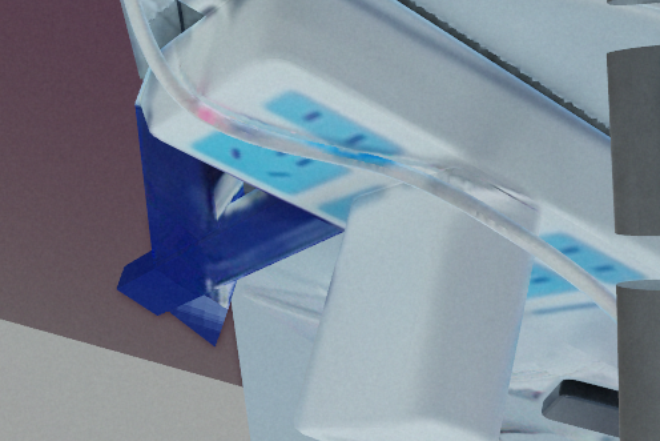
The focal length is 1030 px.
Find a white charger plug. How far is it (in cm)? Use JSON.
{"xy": [406, 280], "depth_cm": 24.1}
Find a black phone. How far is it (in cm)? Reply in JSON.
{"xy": [570, 397], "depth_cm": 48.6}
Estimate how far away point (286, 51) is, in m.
0.22
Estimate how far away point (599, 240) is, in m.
0.27
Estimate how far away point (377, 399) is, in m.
0.23
